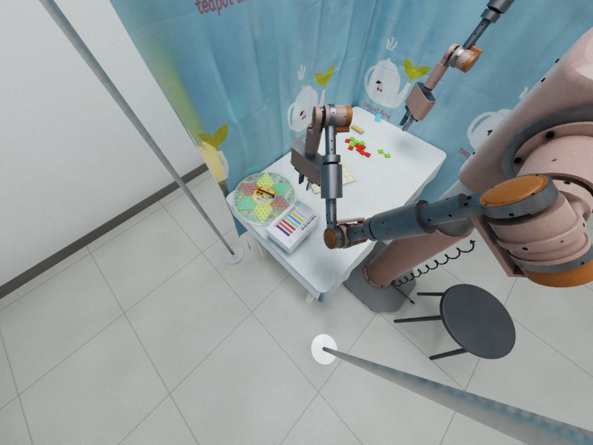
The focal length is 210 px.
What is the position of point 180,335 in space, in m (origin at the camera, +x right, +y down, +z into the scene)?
(-0.737, 0.719, 1.318)

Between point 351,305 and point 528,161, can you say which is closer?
point 528,161

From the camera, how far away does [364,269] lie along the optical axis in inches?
59.18

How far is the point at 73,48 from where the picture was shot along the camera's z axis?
0.99 meters

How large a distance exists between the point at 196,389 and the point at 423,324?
1.45 m

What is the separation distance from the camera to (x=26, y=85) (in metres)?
0.96

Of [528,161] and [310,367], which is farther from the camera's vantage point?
[310,367]

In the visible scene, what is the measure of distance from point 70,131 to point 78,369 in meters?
1.39

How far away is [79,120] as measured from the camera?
1.16 m

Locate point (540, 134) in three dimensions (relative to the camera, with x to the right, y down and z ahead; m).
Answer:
(0.422, -0.152, 0.358)

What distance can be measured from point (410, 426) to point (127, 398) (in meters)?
1.57

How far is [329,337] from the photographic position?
130.8 cm

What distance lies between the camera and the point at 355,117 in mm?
1229

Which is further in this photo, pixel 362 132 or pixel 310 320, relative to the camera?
pixel 310 320

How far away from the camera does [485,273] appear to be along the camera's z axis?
152.9 cm

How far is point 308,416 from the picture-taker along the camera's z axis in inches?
44.63

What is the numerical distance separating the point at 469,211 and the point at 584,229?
109mm

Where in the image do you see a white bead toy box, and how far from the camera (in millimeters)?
(293,233), 784 millimeters
